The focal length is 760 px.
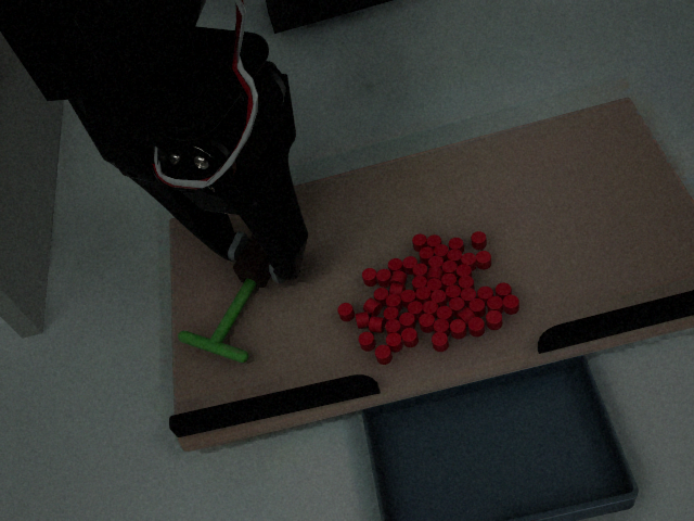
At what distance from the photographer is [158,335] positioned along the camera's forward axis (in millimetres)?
330

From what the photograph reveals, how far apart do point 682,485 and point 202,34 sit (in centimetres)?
21.7

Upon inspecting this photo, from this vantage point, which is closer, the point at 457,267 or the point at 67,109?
the point at 457,267

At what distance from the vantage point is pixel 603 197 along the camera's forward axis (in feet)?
1.002

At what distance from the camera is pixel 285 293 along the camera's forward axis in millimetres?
308

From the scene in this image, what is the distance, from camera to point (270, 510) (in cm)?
27.4

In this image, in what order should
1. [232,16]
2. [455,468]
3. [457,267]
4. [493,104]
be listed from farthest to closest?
[232,16], [493,104], [457,267], [455,468]

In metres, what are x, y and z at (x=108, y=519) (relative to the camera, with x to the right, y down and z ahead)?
(-0.089, 0.097, 0.284)

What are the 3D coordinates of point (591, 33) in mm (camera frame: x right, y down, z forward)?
(126, -117, 390)

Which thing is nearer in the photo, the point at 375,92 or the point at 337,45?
the point at 375,92

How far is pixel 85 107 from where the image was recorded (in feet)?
0.775

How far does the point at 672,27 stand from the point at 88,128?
0.952 feet

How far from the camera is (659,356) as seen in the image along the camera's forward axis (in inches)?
11.01

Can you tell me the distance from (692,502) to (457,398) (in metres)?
0.085

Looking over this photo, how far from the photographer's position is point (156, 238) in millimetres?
364

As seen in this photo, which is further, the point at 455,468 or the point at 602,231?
the point at 602,231

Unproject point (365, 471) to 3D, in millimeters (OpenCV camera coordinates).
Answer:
(7, 77, 275)

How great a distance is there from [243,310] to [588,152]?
16.0 cm

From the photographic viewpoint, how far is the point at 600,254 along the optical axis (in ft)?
0.950

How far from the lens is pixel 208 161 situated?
223 mm

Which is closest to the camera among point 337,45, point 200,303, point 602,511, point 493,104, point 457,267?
point 602,511

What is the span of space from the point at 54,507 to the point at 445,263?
17.8 centimetres

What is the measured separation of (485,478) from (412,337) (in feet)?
0.182
